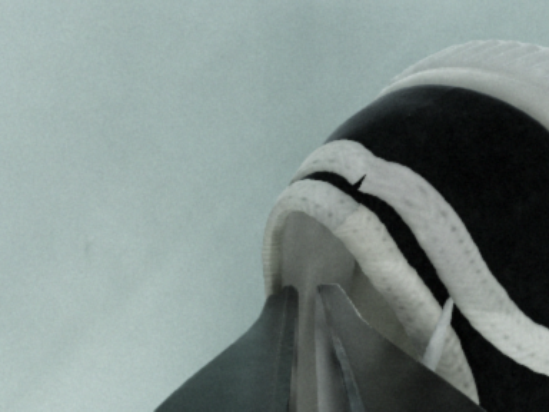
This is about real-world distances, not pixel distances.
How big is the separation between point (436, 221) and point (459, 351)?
1.09 inches

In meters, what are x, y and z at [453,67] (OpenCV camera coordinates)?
(0.042, -0.032, 0.198)

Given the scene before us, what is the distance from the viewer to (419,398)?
14.0 centimetres

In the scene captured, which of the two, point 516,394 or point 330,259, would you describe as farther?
point 330,259

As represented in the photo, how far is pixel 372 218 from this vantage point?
0.164 metres

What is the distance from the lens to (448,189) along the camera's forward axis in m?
0.167

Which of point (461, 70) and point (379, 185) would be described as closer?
point (379, 185)

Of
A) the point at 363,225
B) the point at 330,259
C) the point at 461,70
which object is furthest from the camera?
the point at 330,259

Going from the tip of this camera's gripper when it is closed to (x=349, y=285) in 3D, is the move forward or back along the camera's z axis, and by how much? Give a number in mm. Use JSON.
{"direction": "forward", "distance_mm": 27}

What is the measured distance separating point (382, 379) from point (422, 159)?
0.150ft

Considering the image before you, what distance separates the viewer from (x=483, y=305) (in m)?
0.169

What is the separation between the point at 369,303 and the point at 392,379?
3.23 inches

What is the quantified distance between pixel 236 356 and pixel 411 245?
41 millimetres

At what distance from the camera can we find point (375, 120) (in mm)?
175

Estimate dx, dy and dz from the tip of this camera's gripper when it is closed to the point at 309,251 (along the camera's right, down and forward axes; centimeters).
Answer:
(0.0, -2.2, 1.0)

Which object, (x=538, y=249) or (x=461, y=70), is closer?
(x=538, y=249)

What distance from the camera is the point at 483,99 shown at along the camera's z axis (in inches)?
7.00

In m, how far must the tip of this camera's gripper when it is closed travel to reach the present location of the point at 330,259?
0.028

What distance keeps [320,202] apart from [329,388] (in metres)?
0.037

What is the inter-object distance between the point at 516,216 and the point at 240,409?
0.071 meters

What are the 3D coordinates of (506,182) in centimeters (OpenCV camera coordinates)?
(4.7, -0.5, 17.0)

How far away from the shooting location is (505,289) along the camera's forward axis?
0.171m

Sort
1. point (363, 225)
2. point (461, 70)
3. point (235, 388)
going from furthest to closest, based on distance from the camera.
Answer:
point (461, 70), point (363, 225), point (235, 388)

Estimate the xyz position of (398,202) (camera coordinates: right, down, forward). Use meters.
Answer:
(0.024, -0.001, 0.165)

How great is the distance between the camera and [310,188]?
16.7cm

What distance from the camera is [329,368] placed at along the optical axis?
169 millimetres
